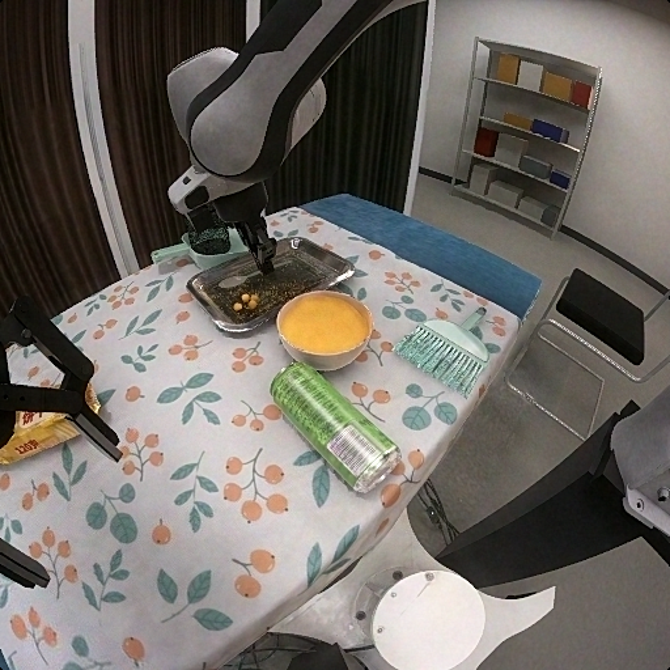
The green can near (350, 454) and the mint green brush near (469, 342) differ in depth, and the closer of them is the green can.
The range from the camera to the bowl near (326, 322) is 41.2 cm.
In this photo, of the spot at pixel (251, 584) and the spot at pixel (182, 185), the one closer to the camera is the spot at pixel (251, 584).
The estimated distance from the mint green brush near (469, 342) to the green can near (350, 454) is 26.5 cm.
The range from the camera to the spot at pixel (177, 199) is 33.5 cm.
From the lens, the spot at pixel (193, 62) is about 22.6 cm away.
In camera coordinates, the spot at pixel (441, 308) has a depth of 51.0 cm.
